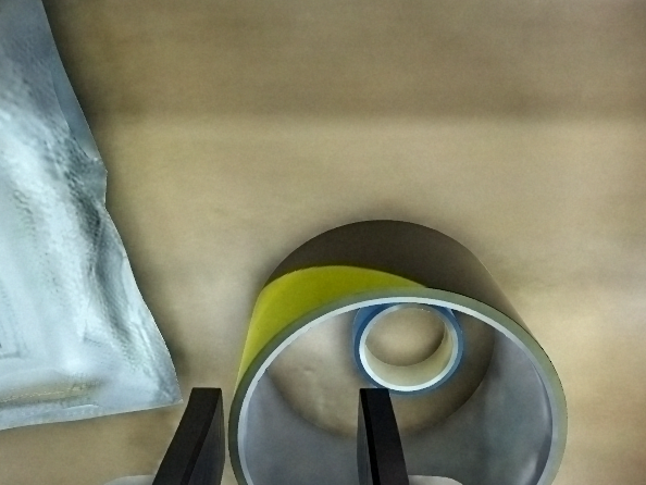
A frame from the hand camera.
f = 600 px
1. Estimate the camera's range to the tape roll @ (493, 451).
7.1 inches
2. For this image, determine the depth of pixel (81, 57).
6.7 inches
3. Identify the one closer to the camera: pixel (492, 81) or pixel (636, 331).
Pixel (492, 81)
